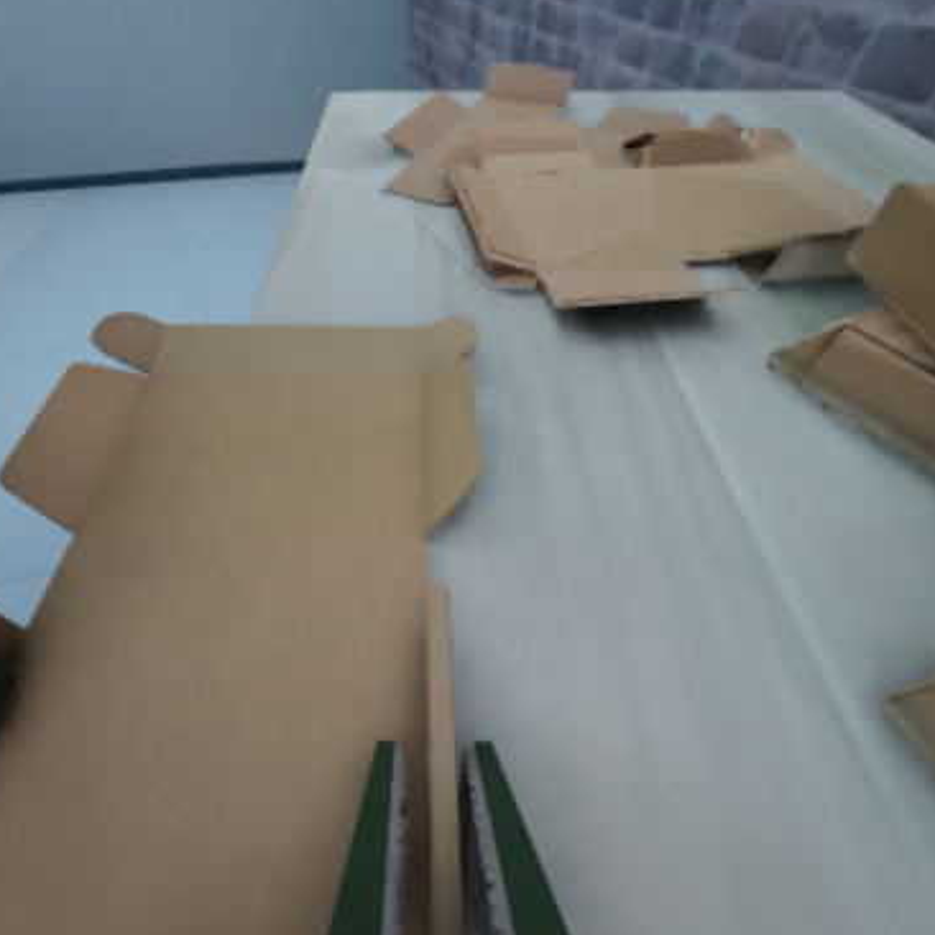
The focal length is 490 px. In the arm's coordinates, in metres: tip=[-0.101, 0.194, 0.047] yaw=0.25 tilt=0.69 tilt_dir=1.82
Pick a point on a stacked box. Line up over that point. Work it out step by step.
Stacked box: at (915, 238)
Going straight down, the gripper lands at: (432, 800)
Error right in the picture ~ 0.219 m
Error up in the picture ~ 0.203 m
Picture right, in the arm's axes = (cos(yaw), sin(yaw)) = (cos(0.25), sin(0.25)) = (0.969, 0.247)
Picture up, in the arm's axes = (-sin(yaw), cos(yaw)) = (-0.247, 0.969)
Move = error right * picture right + error up * picture up = 0.219 * (0.969, 0.247) + 0.203 * (-0.247, 0.969) = (0.162, 0.251) m
Target = tip + move = (-0.101, 0.194) + (0.162, 0.251) = (0.061, 0.445) m
Distance to move = sqrt(0.162**2 + 0.251**2) = 0.299 m
Lined up before moving (within 0.02 m)? 0.299 >= 0.02, so no
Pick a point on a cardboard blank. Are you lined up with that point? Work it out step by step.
Cardboard blank: at (576, 218)
Going straight down, the gripper lands at: (432, 800)
Error right in the picture ~ 0.115 m
Error up in the picture ~ 0.356 m
Picture right, in the arm's axes = (cos(yaw), sin(yaw)) = (cos(0.25), sin(0.25)) = (0.969, 0.247)
Picture up, in the arm's axes = (-sin(yaw), cos(yaw)) = (-0.247, 0.969)
Move = error right * picture right + error up * picture up = 0.115 * (0.969, 0.247) + 0.356 * (-0.247, 0.969) = (0.024, 0.373) m
Target = tip + move = (-0.101, 0.194) + (0.024, 0.373) = (-0.077, 0.567) m
Distance to move = sqrt(0.024**2 + 0.373**2) = 0.374 m
Lined up (within 0.02 m)? 0.374 >= 0.02, so no
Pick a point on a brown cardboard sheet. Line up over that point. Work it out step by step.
Brown cardboard sheet: at (680, 200)
Going straight down, the gripper lands at: (432, 800)
Error right in the picture ~ 0.200 m
Error up in the picture ~ 0.383 m
Picture right, in the arm's axes = (cos(yaw), sin(yaw)) = (cos(0.25), sin(0.25)) = (0.969, 0.247)
Picture up, in the arm's axes = (-sin(yaw), cos(yaw)) = (-0.247, 0.969)
Move = error right * picture right + error up * picture up = 0.200 * (0.969, 0.247) + 0.383 * (-0.247, 0.969) = (0.099, 0.421) m
Target = tip + move = (-0.101, 0.194) + (0.099, 0.421) = (-0.002, 0.615) m
Distance to move = sqrt(0.099**2 + 0.421**2) = 0.432 m
Lined up before moving (within 0.02 m)? 0.432 >= 0.02, so no
